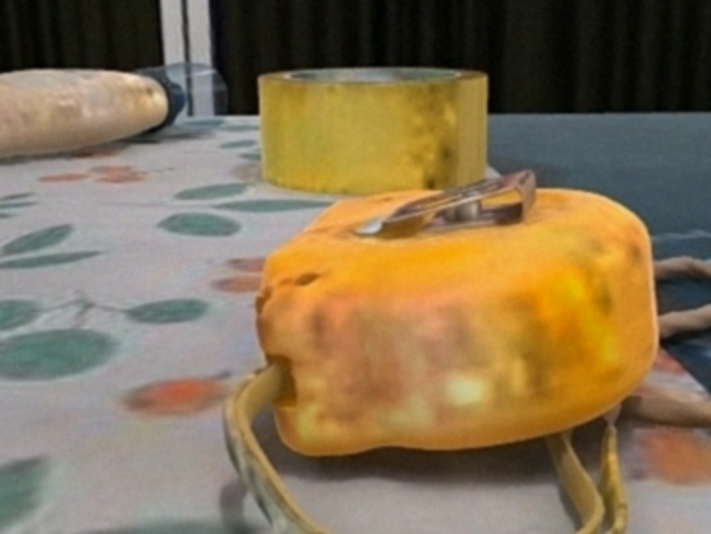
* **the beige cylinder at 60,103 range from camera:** 54.0 centimeters
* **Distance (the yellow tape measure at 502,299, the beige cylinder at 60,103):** 42.2 centimeters
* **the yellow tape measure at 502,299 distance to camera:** 16.3 centimeters
